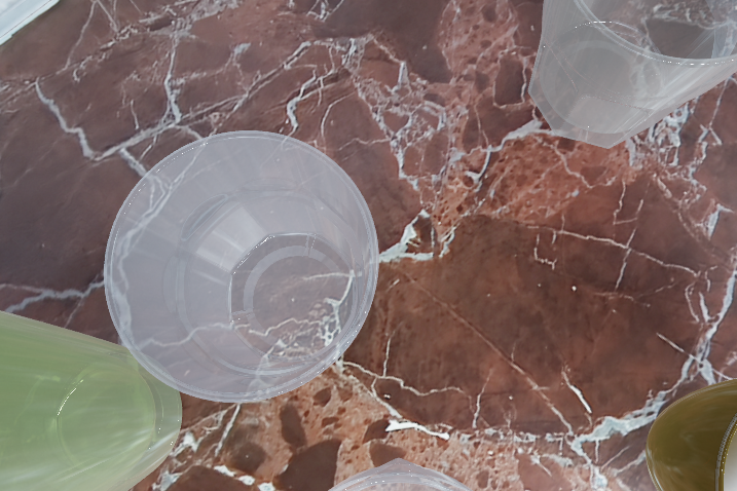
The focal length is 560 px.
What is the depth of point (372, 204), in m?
0.26
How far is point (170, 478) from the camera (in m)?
0.24
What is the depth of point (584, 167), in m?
0.26
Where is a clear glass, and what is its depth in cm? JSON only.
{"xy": [291, 268], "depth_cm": 25.0}
